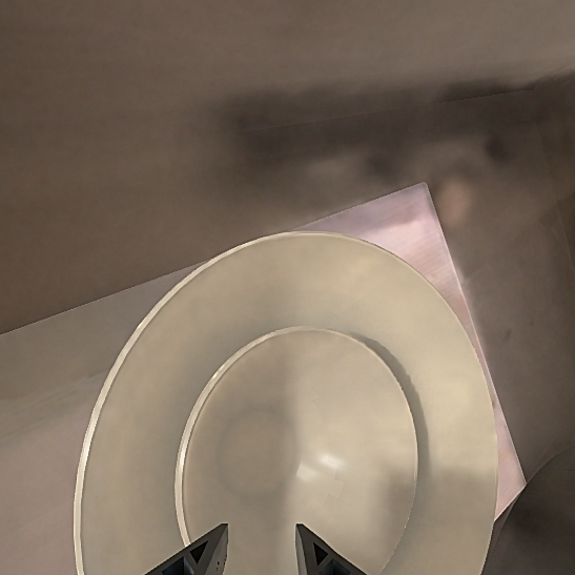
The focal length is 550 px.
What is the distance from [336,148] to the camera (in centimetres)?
29.3

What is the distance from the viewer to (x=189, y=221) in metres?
0.244

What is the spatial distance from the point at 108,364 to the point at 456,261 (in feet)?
0.710

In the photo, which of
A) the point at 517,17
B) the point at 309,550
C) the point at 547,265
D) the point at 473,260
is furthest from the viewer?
the point at 547,265

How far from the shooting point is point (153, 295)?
8.72 inches

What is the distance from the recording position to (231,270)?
176 mm

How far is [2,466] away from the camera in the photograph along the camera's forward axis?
7.33 inches

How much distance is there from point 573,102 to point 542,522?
0.282 metres

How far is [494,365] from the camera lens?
1.124ft

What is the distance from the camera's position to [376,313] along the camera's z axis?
222 millimetres

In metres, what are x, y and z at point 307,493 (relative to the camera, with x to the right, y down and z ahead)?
(0.008, 0.086, 0.226)

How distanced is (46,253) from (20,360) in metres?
0.042

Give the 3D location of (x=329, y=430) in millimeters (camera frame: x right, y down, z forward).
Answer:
(18, 61, 231)

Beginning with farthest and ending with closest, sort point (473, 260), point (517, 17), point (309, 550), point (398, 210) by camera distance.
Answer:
1. point (473, 260)
2. point (398, 210)
3. point (517, 17)
4. point (309, 550)

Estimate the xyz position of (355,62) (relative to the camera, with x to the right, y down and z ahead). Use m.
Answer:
(0.029, -0.096, 0.239)

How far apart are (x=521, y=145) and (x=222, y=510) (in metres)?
0.314

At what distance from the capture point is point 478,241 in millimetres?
347

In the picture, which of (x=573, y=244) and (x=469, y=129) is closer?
(x=469, y=129)

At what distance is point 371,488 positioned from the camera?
220mm

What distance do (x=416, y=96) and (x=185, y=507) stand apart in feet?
0.838

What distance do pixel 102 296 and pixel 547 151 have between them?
1.079ft

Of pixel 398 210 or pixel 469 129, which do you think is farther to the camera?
pixel 469 129

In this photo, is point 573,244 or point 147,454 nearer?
point 147,454
